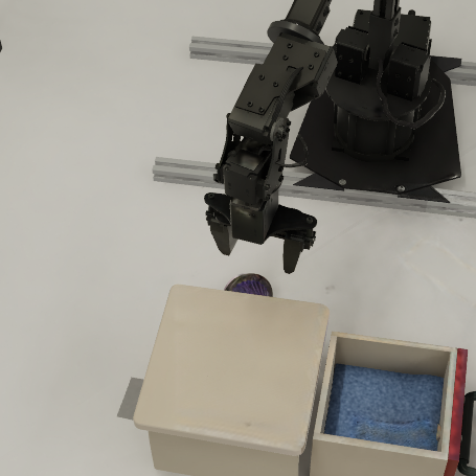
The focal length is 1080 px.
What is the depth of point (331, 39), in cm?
136.3
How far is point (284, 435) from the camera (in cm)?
90.1
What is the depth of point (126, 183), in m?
1.23
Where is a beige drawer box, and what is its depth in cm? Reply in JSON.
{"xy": [240, 413], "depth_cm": 91.5}
